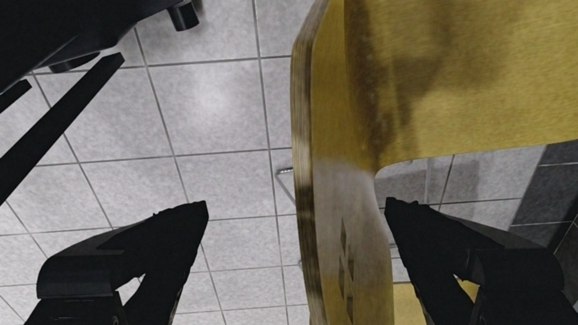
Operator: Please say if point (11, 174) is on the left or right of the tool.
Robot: Left, I think.
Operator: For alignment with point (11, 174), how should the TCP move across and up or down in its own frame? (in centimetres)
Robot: Move 33.3 centimetres left and 12.1 centimetres down.
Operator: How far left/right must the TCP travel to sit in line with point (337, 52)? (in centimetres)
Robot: Approximately 3.2 centimetres right.
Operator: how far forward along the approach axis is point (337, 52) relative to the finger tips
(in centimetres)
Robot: 15.4 centimetres forward.
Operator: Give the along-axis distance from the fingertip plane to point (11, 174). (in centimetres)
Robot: Something like 23.0 centimetres.
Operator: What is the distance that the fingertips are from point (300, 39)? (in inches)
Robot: My estimate: 2.8 inches.
